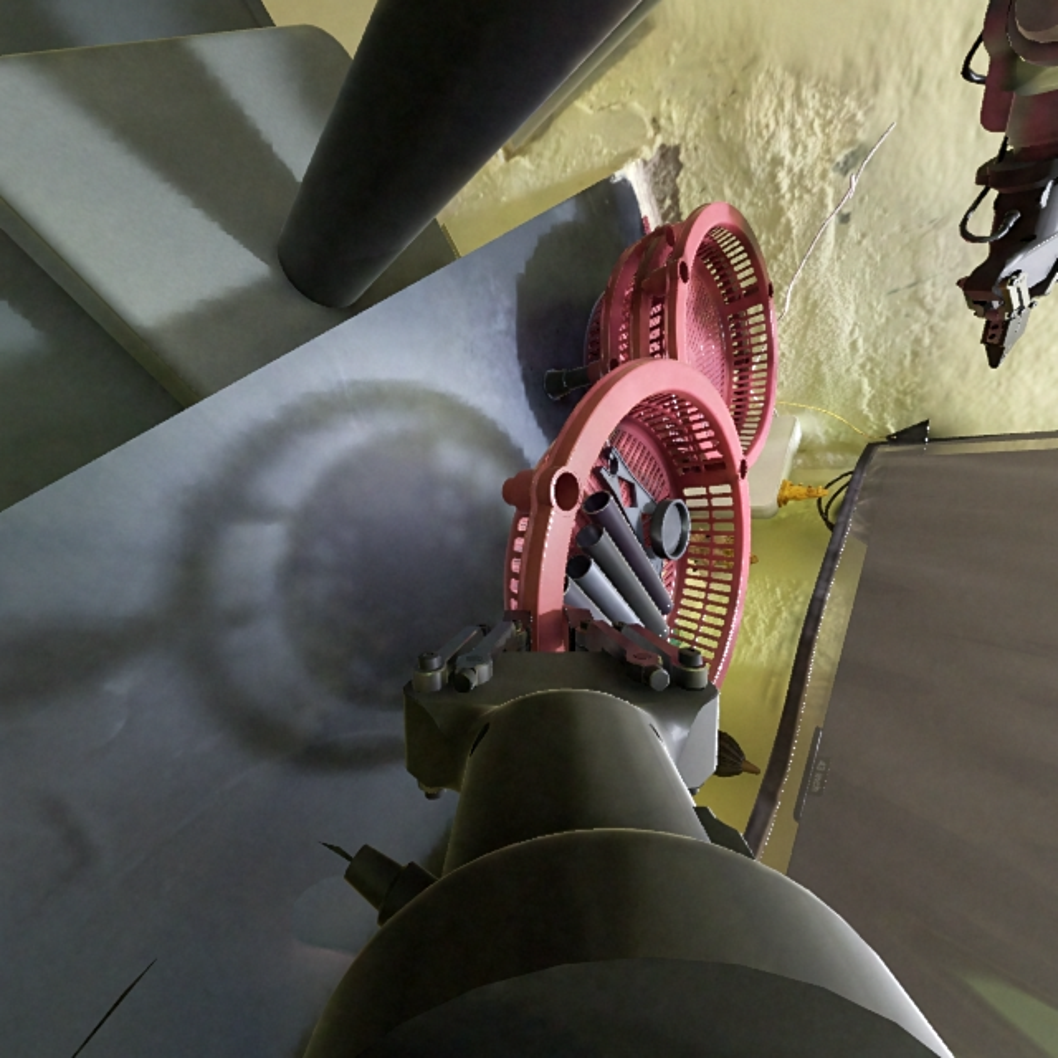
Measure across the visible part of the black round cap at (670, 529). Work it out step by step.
True span ≈ 5.4 cm
Edge pixels: (670, 499), (670, 560)
Span in the image = 560 - 499 = 61 px
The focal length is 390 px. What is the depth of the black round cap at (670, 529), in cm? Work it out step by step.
Depth = focal length × true span / span in the image = 390 × 5.4 / 61 = 34.5 cm
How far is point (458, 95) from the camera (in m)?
0.314
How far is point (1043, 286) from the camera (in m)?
0.371
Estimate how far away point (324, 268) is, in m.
0.561
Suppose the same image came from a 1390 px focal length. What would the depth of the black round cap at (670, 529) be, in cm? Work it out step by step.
Depth = focal length × true span / span in the image = 1390 × 5.4 / 61 = 123.0 cm
